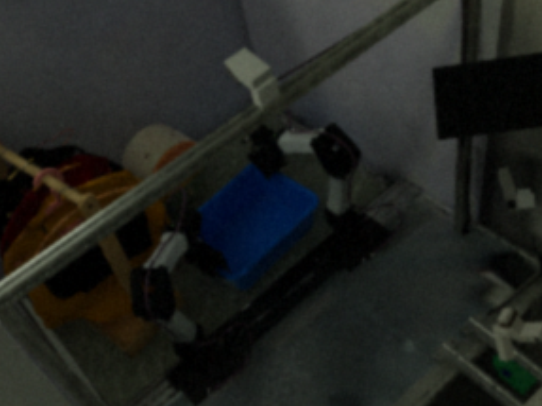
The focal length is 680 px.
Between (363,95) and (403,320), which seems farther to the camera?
(363,95)

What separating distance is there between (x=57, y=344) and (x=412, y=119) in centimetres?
191.8

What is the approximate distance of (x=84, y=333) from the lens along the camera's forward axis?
213.2 centimetres

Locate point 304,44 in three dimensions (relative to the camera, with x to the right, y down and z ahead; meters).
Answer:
(0.112, -0.517, 2.257)

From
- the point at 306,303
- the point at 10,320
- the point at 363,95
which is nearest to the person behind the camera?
the point at 10,320

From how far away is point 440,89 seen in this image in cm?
155.1

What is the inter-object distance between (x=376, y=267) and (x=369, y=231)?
0.14 m

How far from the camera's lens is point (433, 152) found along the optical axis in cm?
207.4

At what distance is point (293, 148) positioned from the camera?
1.97 meters

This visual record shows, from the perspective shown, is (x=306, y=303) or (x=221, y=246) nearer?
(x=306, y=303)

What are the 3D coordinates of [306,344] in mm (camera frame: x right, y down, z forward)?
(104, 407, 1951)

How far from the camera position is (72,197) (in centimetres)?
170.5

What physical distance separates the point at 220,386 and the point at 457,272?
76.8 centimetres

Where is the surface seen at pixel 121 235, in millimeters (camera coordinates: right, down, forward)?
(-417, 91, 1912)

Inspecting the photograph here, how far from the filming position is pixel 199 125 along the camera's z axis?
257.8 cm

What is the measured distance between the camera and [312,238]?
2197 millimetres

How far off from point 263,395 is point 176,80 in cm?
113.7

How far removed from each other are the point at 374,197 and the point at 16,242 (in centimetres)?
112.0

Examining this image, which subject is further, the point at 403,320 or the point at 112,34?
the point at 112,34

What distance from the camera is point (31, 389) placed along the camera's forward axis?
292.0cm

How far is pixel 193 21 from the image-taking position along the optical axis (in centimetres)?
232.2

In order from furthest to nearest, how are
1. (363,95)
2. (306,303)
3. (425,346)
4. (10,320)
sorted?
(363,95)
(306,303)
(425,346)
(10,320)

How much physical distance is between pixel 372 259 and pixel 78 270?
2.861 feet
